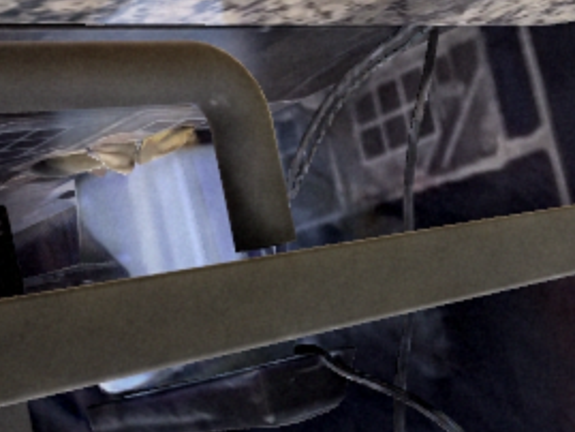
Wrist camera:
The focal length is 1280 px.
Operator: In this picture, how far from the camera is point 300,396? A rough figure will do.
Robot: 70 centimeters
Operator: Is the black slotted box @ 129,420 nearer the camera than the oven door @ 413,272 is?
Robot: no
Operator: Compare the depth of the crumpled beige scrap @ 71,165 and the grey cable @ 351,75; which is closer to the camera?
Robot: the grey cable
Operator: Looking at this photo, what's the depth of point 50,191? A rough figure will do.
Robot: 87 centimeters
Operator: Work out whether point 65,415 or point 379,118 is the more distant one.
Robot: point 65,415
